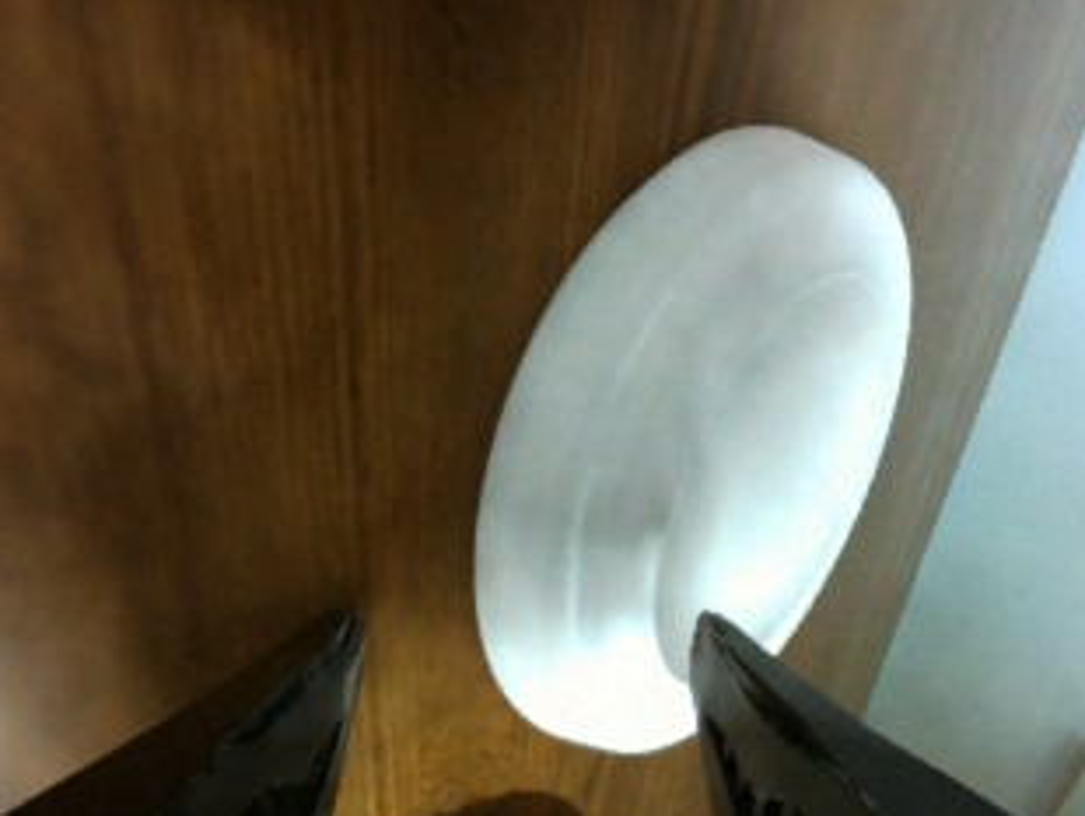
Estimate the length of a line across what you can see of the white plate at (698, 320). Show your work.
Physical size ≈ 14.4 cm
Opposite edges: (557, 734), (819, 143)
Size in the image = √((819 − 557)² + (734 − 143)²) = 646 px
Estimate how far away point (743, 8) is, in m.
0.116
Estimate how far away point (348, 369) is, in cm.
8.6
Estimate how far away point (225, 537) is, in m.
0.082
